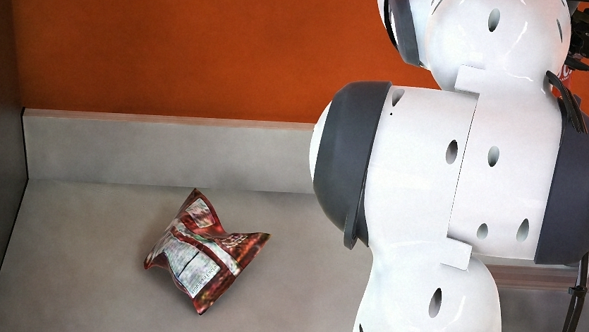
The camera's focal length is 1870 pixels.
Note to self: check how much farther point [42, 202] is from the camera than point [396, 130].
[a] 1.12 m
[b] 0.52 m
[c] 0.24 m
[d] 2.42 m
a
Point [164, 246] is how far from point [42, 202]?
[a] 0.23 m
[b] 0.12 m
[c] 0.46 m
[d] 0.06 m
a
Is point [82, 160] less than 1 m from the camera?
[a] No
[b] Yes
a
